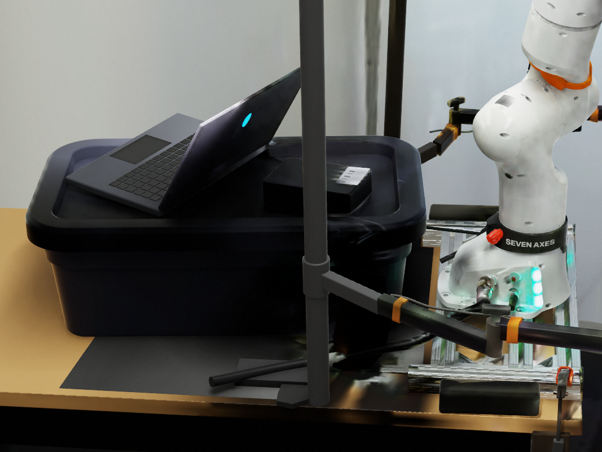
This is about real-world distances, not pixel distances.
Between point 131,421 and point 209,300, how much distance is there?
35.4 cm

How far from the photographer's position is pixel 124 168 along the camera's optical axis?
116.23 inches

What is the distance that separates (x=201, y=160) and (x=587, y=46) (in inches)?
25.55

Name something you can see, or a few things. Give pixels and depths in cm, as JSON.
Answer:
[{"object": "laptop", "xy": [178, 175], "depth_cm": 276.0}]

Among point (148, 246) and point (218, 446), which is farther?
point (218, 446)

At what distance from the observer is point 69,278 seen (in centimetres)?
282.2

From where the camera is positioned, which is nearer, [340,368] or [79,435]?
[340,368]

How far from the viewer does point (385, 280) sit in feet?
8.85

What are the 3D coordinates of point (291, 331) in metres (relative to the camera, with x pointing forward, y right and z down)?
(2.877, -0.016, 0.178)

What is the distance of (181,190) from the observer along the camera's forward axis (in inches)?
111.37

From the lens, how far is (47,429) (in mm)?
3097

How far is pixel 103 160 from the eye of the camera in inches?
117.24

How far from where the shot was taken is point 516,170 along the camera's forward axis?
2718 mm

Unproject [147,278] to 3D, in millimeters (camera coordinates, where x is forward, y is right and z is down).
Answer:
(2817, -253, 86)

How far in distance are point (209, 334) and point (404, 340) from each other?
13.64 inches

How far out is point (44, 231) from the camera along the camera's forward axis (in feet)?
9.03

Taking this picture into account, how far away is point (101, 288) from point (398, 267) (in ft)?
1.62
